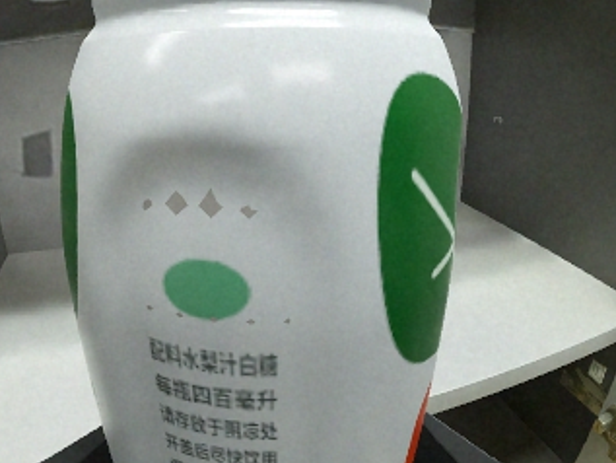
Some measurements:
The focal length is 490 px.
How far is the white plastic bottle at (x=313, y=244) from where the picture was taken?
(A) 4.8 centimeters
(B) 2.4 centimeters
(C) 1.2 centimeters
A
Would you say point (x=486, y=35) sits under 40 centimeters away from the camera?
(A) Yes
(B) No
B
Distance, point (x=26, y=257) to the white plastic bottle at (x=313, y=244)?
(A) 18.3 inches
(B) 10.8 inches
A
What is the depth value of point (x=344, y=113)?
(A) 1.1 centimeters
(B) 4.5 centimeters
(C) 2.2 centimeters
B
